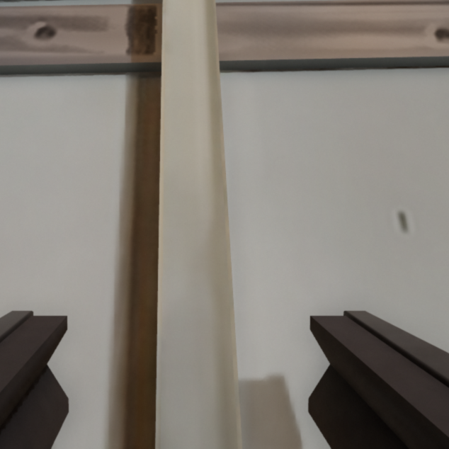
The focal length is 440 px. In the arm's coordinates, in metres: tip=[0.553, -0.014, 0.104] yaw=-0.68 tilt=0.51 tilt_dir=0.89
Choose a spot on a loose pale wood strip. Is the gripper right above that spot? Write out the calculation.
Loose pale wood strip: at (187, 53)
Going straight down, the gripper lands at: (185, 370)
Gap right in the picture ≈ 0.000 m
Gap up in the picture ≈ 0.073 m
Picture right, in the arm's axes = (cos(yaw), sin(yaw)) = (cos(-0.68), sin(-0.68)) = (0.778, -0.629)
Picture up, in the arm's axes = (-sin(yaw), cos(yaw)) = (0.629, 0.778)
Move = gap right × picture right + gap up × picture up = 0.000 × (0.778, -0.629) + 0.073 × (0.629, 0.778) = (0.046, 0.057) m
New position = tip + move = (0.553, -0.014) + (0.046, 0.057) = (0.599, 0.043) m
Distance to move = √(0.046² + 0.057²) = 0.073 m
Lined up (within 0.02 m)? 0.073 ≥ 0.02, so no
